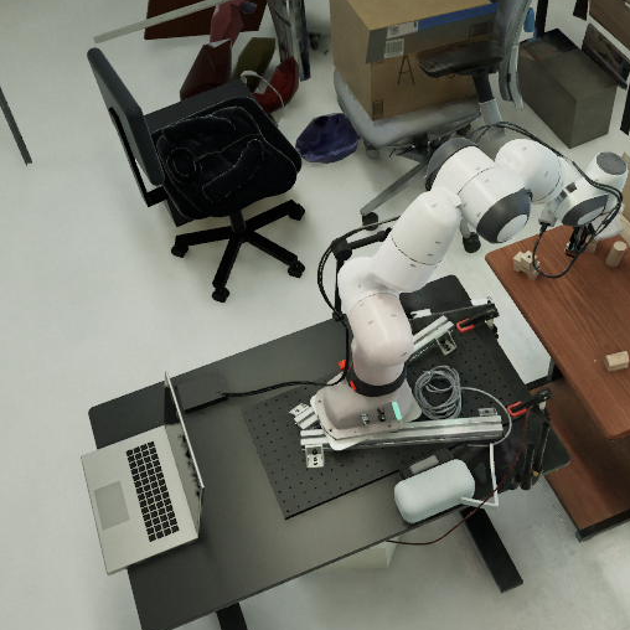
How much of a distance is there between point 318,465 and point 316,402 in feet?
0.474

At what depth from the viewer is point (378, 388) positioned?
1897 mm

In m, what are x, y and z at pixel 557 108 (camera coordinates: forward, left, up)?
(3.487, -0.966, 0.823)

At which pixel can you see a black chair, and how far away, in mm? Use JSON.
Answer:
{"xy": [133, 138], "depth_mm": 2637}

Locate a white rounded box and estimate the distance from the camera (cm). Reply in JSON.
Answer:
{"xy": [458, 478], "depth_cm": 188.0}

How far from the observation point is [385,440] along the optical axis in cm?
199.5

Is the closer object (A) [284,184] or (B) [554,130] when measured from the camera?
(A) [284,184]

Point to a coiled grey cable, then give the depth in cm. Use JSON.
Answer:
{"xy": [434, 373], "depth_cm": 209.0}

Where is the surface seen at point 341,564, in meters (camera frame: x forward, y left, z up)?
(2.558, -0.077, -0.724)

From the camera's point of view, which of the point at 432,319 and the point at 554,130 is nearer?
the point at 432,319

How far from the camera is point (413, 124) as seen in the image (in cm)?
287.4

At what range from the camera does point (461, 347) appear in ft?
7.086

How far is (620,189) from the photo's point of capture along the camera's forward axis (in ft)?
6.215

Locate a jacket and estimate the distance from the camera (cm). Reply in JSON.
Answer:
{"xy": [222, 176], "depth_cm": 284.4}

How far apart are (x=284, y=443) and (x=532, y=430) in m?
0.573

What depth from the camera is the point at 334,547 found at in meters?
1.903

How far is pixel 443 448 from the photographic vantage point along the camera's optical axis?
200.2 cm

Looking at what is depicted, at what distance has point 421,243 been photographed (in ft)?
5.188

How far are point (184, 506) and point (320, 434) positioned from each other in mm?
344

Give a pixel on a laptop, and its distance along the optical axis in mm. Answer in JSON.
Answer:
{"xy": [146, 484], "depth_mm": 2029}

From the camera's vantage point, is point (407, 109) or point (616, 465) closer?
point (616, 465)

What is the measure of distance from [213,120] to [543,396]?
61.75 inches

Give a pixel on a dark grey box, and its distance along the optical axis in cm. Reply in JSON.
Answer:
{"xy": [585, 110], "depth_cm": 339.1}
